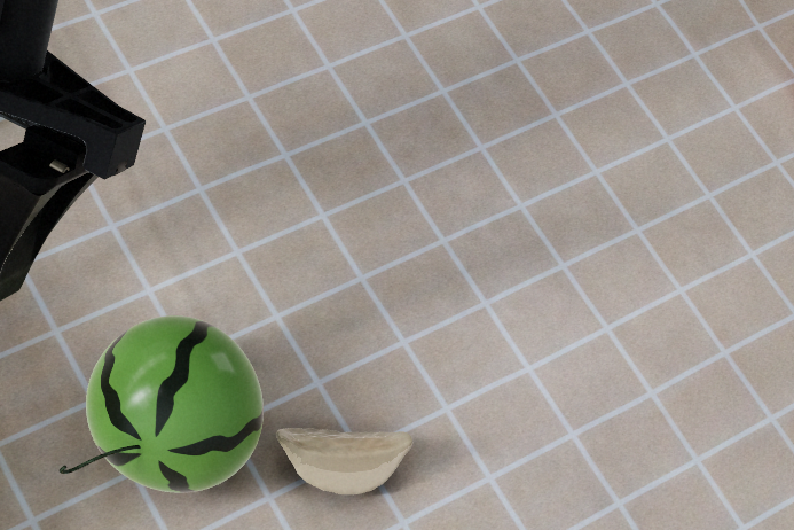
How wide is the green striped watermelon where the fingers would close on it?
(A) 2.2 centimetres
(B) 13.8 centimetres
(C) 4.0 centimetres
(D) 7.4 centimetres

D

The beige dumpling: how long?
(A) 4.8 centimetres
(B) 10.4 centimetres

A

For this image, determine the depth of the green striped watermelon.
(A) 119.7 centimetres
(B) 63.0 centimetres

B

